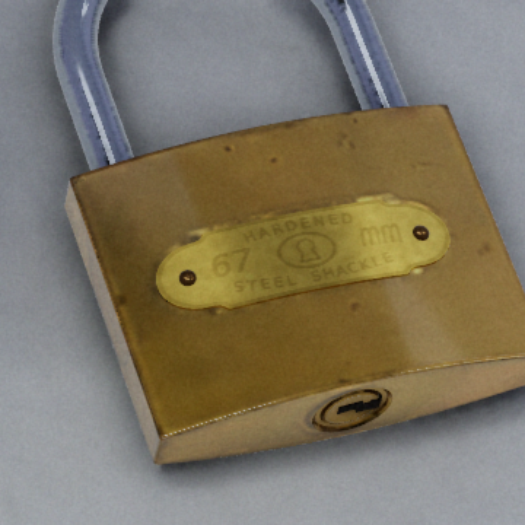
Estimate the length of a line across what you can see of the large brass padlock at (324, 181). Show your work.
Real size ≈ 6.8 cm
Opposite edges: (84, 264), (459, 135)
Size in pixels = √((459 - 84)² + (264 - 135)²) = 397 px
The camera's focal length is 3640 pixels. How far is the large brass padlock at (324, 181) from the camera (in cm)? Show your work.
Depth = focal length · real size / size in pixels = 3640 · 6.8 / 397 = 62.3 cm
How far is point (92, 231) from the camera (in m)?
0.59
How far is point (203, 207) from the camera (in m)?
0.59
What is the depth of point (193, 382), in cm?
57.5
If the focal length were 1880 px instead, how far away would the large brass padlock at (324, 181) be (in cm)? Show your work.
Depth = focal length · real size / size in pixels = 1880 · 6.8 / 397 = 32.2 cm
